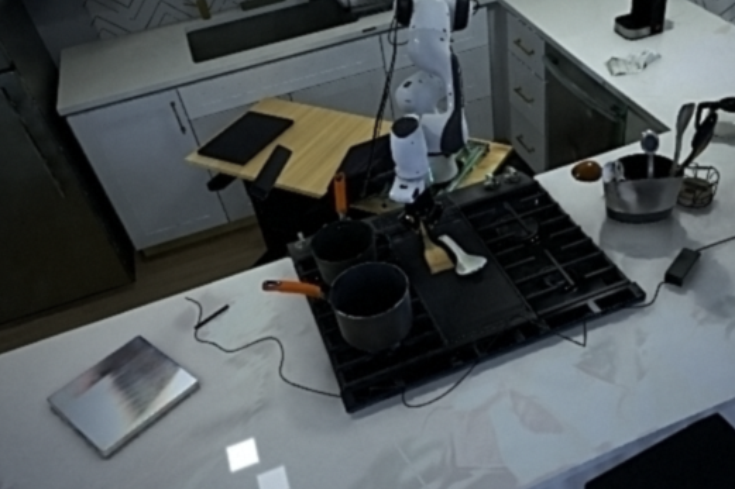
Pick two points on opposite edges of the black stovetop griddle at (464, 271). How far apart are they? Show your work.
True size ≈ 23.5 cm
Endpoints: (418, 297), (493, 256)
Apparent size = √((493 - 418)² + (297 - 256)²) = 85 px
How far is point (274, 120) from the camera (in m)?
2.899
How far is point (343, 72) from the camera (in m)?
3.164
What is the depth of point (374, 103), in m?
3.322
